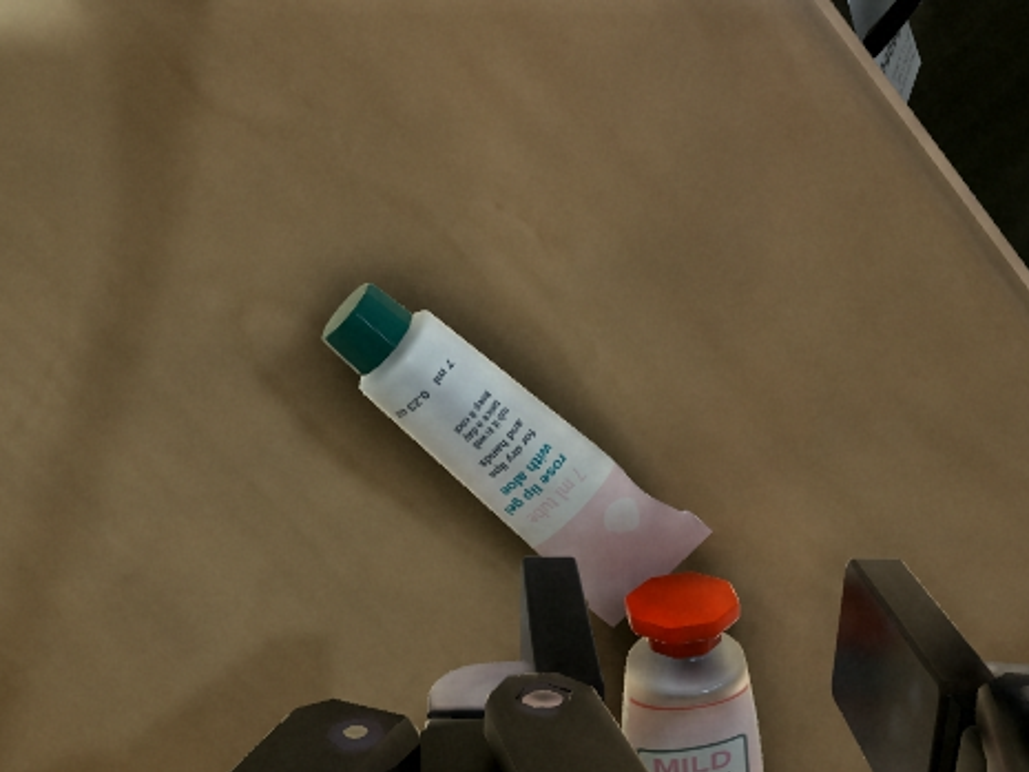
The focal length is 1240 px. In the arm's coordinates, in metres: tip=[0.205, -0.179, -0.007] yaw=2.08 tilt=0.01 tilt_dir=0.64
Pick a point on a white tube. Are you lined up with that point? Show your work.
White tube: at (523, 445)
Where the gripper would land: (668, 529)
Gap right in the picture ≈ -0.024 m
Gap up in the picture ≈ 0.017 m
Picture right, in the arm's axes = (cos(yaw), sin(yaw)) = (cos(2.08), sin(2.08)) = (-0.487, 0.873)
Picture up, in the arm's axes = (-sin(yaw), cos(yaw)) = (-0.873, -0.487)
Move = gap right × picture right + gap up × picture up = -0.024 × (-0.487, 0.873) + 0.017 × (-0.873, -0.487) = (-0.003, -0.029) m
New position = tip + move = (0.205, -0.179) + (-0.003, -0.029) = (0.202, -0.208) m
Distance to move = √((-0.003)² + (-0.029)²) = 0.029 m
Lined up (within 0.02 m)? 0.029 ≥ 0.02, so no
